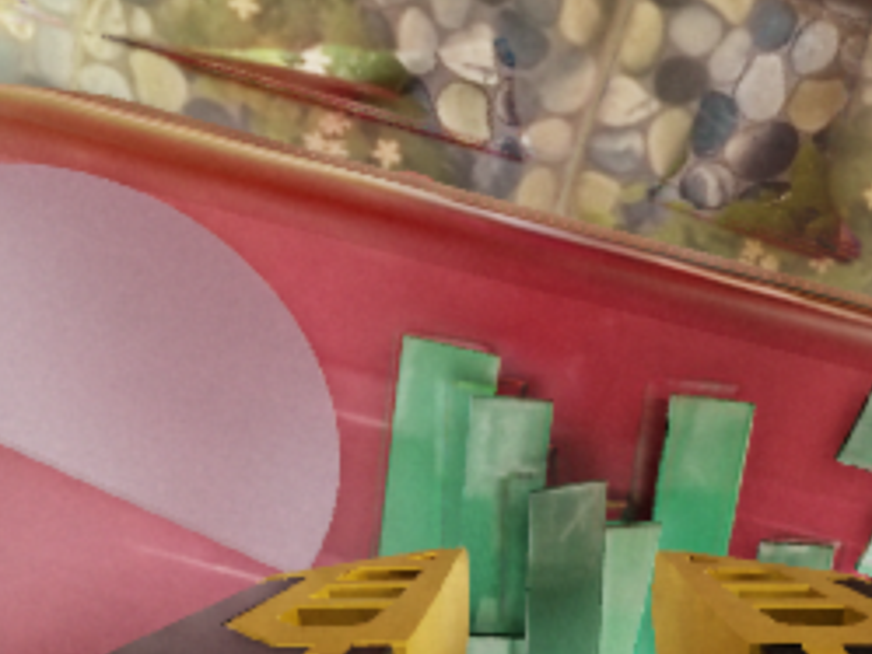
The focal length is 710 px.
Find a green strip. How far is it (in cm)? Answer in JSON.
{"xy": [569, 596], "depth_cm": 13.4}
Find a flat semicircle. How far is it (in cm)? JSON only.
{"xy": [152, 333], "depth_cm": 12.6}
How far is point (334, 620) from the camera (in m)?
0.081
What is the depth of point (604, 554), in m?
0.133
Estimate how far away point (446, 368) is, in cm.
12.9
